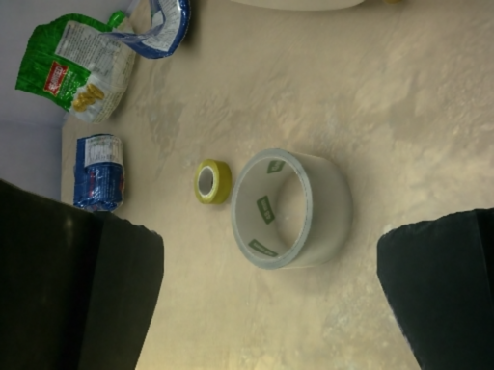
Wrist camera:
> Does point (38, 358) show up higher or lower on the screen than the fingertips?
Lower
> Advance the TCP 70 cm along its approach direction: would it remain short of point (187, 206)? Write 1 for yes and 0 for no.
0
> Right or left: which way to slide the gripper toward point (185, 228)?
Left
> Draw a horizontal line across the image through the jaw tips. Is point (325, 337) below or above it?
Below
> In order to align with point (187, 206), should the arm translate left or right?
Left
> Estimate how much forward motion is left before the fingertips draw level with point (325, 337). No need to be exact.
Around 11 cm
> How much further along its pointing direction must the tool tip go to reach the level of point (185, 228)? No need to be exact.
Around 29 cm
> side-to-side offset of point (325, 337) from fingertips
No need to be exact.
5 cm right
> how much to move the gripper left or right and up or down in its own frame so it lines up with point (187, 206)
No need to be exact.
8 cm left, then 19 cm down
